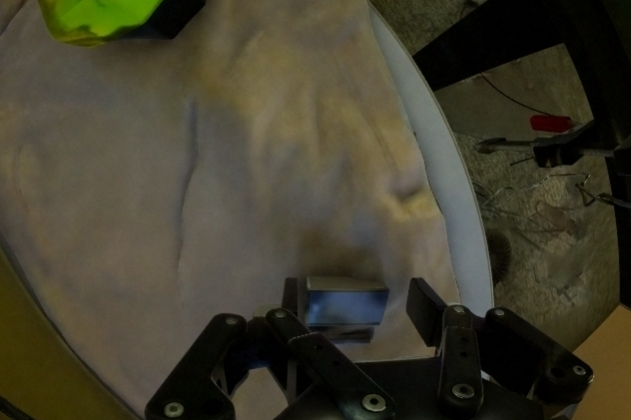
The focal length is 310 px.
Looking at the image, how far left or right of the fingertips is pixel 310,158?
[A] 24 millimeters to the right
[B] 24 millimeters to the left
B
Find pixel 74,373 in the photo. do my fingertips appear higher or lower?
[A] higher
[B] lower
A
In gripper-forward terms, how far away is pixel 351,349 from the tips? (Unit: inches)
0.3 inches
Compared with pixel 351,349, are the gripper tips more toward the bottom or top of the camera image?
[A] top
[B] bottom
A
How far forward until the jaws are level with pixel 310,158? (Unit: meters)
0.007 meters
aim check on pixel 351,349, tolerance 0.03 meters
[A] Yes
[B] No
B
